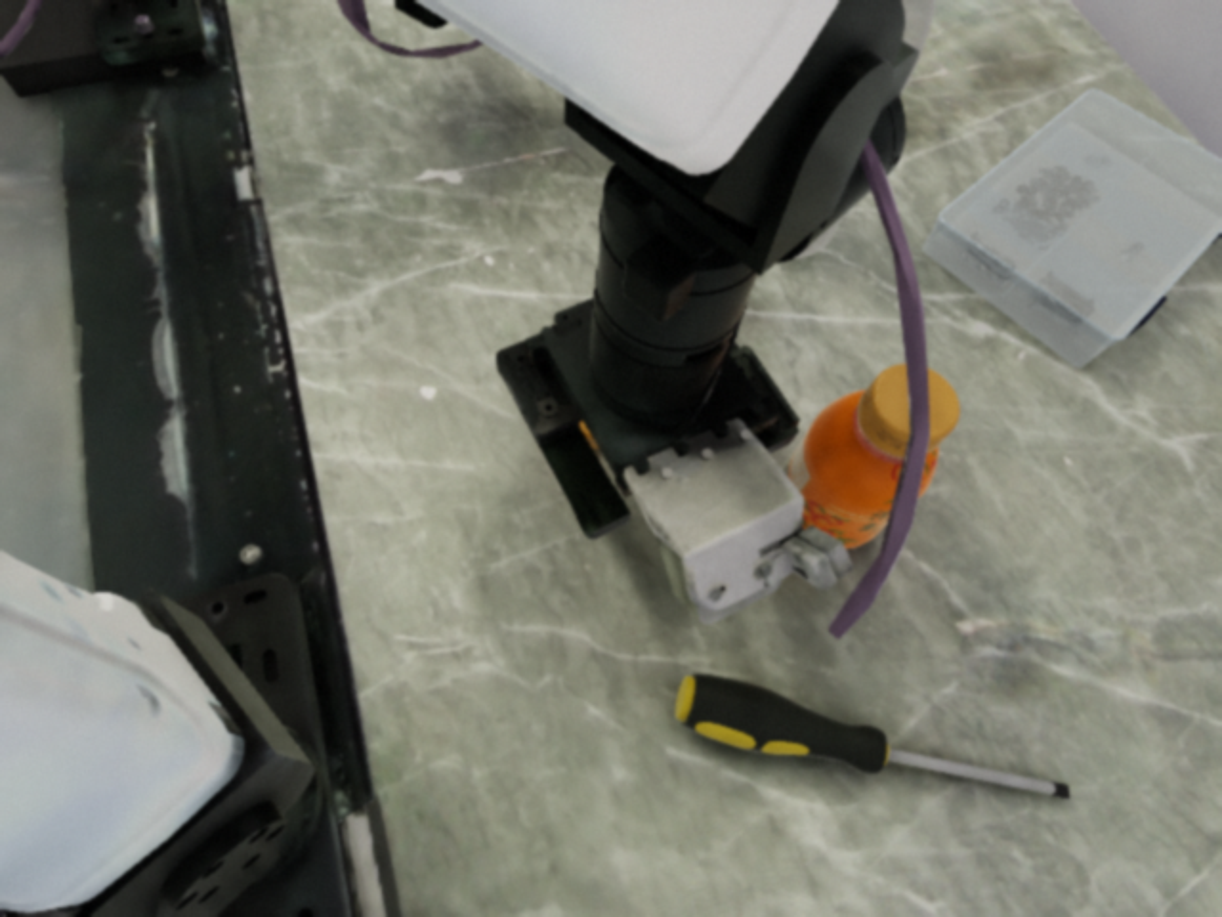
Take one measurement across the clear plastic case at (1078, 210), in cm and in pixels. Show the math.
Real size ≈ 14.0 cm
Opposite edges: (1010, 152), (1168, 288)
Size in the image = √((1168 - 1010)² + (288 - 152)²) = 208 px
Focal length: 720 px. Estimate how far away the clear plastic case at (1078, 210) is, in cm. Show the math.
Depth = focal length × real size / size in the image = 720 × 14.0 / 208 = 48.5 cm
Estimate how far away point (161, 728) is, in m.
0.162
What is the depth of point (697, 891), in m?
0.336
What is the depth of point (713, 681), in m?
0.349
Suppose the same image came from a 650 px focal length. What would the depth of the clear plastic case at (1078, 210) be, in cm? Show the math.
Depth = focal length × real size / size in the image = 650 × 14.0 / 208 = 43.8 cm
